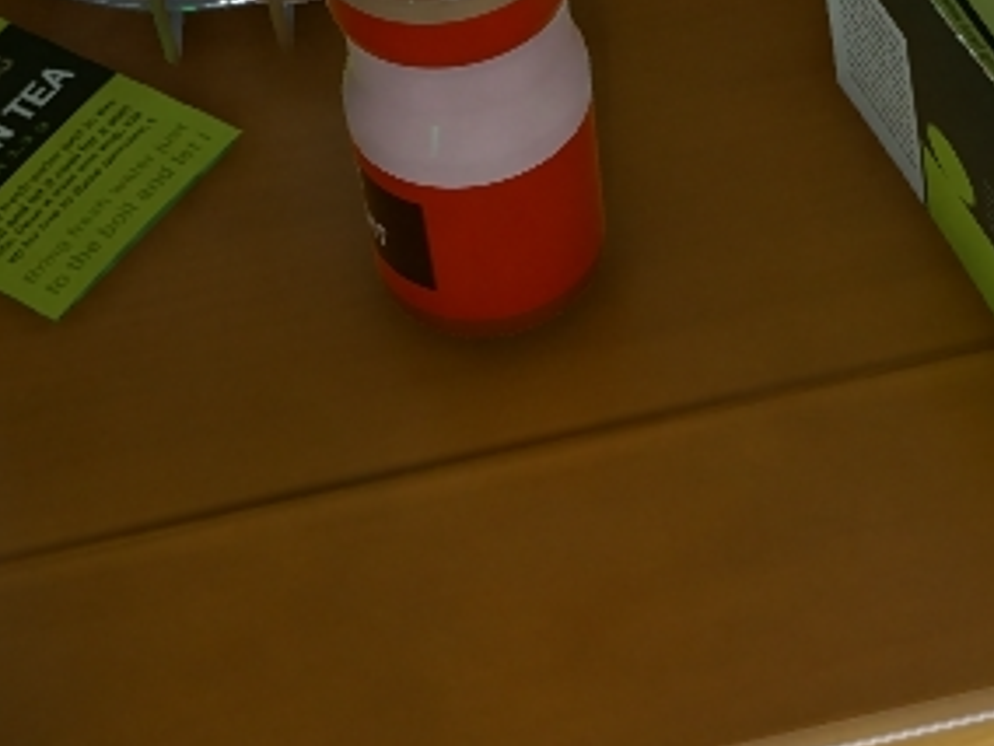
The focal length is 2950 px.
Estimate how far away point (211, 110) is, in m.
0.692
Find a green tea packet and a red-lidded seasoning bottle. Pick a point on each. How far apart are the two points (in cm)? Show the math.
Green tea packet: pixel (64, 204), depth: about 67.3 cm
Red-lidded seasoning bottle: pixel (435, 180), depth: about 59.4 cm
Difference in the image plane: about 8.9 cm
Depth difference = 67.3 - 59.4 = 7.9 cm
Distance = sqrt(difference in the image plane^2 + depth difference^2) = sqrt(8.9^2 + 7.9^2) = 11.9 cm
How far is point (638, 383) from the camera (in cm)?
62.4
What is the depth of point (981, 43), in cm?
60.3
